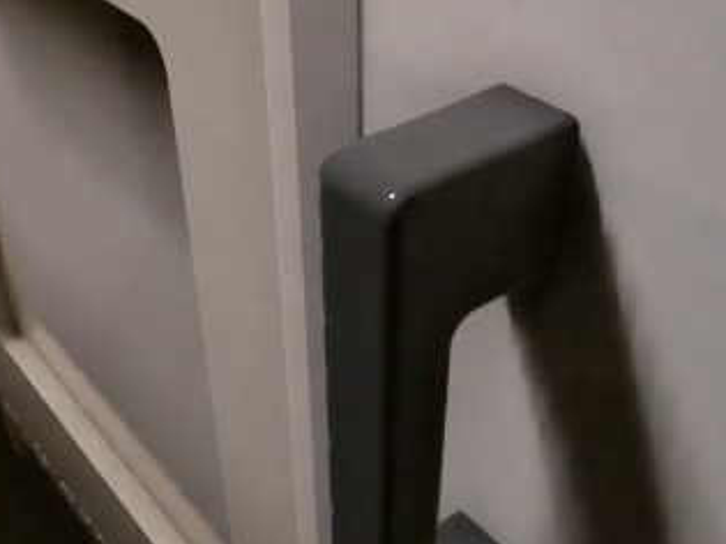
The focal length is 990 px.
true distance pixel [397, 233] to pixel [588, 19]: 28 mm
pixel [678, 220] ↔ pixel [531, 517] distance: 58 mm
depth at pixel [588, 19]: 102 mm
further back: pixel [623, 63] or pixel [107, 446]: Pixel [107, 446]
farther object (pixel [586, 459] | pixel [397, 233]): Pixel [586, 459]
